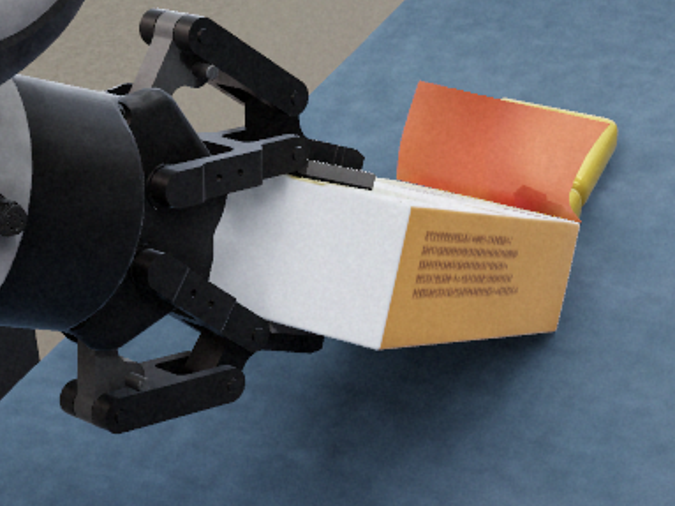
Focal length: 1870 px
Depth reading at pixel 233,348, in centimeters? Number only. 62.9
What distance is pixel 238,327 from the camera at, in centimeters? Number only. 62.1
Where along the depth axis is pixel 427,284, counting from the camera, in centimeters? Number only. 64.6
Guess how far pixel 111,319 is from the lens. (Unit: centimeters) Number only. 58.2
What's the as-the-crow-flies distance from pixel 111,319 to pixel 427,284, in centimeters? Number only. 12.0
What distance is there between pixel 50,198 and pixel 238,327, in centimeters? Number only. 11.6
